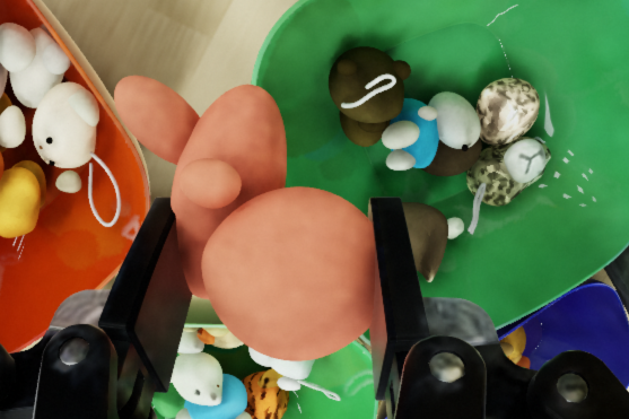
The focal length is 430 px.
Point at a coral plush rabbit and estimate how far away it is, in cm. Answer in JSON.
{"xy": [252, 238], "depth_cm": 7.2}
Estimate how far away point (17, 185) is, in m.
0.197
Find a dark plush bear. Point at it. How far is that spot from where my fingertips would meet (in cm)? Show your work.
Where the fingertips would meet: at (278, 226), depth ~ 9.9 cm
Dark plush bear: at (365, 94), depth ~ 19.8 cm
Ahead = object depth - fingertip depth = 19.8 - 9.9 = 9.9 cm
Right of the fingertips ~ 3.1 cm
Down from the fingertips ~ -5.0 cm
Total distance = sqrt(ahead**2 + right**2 + down**2) = sqrt(9.9**2 + 3.1**2 + (-5.0)**2) = 11.5 cm
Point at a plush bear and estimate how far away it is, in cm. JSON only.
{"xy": [444, 112], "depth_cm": 22.5}
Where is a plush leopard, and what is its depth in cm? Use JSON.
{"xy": [498, 164], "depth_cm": 23.8}
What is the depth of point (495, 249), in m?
0.251
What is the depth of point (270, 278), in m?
0.070
